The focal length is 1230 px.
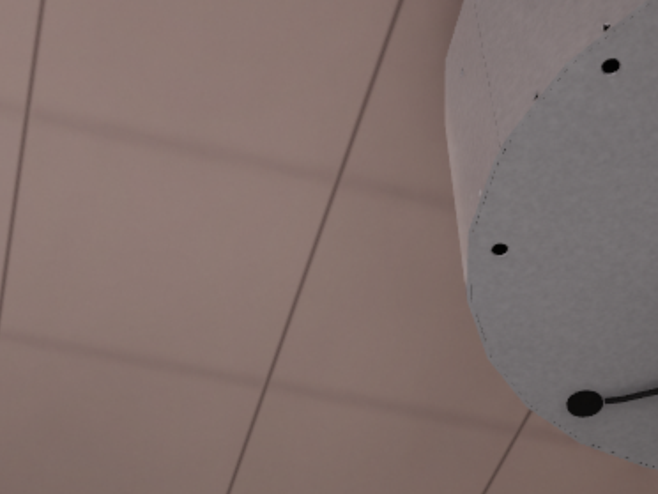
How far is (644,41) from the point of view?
0.752m

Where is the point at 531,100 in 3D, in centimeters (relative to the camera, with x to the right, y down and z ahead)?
(13.0, -9.4, 78.7)

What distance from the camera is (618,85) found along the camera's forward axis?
2.538 feet

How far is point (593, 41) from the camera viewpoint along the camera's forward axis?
2.469 feet

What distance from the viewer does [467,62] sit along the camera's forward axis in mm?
933

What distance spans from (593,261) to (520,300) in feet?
0.198

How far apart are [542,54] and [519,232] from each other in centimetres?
12.8

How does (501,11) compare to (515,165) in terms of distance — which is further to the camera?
(501,11)

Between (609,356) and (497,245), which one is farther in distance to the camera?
(609,356)

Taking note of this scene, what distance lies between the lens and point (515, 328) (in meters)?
0.914

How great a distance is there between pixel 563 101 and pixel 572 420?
307mm

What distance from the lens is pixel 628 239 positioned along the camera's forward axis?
0.857 metres

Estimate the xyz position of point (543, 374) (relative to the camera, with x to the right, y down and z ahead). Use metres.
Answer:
(0.164, 0.097, 0.947)

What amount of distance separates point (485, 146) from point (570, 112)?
74mm

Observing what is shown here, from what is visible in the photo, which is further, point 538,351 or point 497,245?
point 538,351

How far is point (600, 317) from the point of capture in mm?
907

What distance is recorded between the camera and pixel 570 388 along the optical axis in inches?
37.68

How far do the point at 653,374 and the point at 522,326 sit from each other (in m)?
0.117

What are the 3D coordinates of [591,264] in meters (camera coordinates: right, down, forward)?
(0.185, 0.012, 0.873)

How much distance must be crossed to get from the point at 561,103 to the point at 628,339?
0.225 meters

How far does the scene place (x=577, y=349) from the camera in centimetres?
92.9
